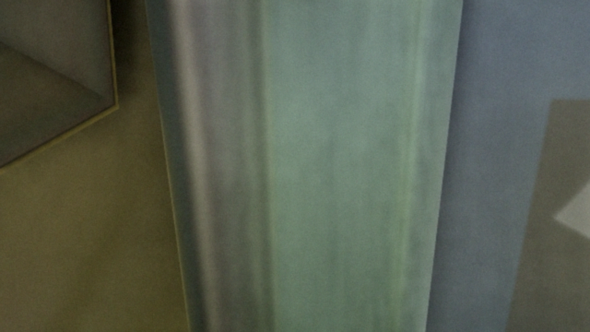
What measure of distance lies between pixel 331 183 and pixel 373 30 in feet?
0.051

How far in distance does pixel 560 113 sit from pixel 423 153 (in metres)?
0.016

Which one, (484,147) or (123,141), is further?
(123,141)

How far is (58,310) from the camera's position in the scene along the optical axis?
138 mm

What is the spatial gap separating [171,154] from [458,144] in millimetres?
30

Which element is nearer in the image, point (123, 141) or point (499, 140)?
point (499, 140)

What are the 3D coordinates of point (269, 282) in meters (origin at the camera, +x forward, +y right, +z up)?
(0.070, -0.003, -0.012)

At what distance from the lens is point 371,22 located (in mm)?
61

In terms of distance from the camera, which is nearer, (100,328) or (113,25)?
(113,25)

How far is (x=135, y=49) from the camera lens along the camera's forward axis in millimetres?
110

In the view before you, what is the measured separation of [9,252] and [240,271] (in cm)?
7.9

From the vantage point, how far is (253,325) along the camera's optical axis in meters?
0.072

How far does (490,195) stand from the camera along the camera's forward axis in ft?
0.253

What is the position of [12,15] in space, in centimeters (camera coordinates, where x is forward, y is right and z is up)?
(8.8, -3.5, 1.9)

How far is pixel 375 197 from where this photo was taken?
0.234ft

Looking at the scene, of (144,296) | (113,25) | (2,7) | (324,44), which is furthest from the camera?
(144,296)

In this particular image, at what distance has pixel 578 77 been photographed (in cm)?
7.0

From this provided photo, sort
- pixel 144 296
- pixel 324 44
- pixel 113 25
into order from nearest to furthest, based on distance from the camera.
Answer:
pixel 324 44, pixel 113 25, pixel 144 296

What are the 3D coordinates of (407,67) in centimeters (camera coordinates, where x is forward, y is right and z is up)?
(6.3, 1.0, 0.9)

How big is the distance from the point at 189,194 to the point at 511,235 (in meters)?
0.038

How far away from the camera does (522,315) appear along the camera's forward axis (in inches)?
3.41

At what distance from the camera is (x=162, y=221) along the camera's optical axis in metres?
0.127

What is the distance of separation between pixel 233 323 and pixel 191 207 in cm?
1.4
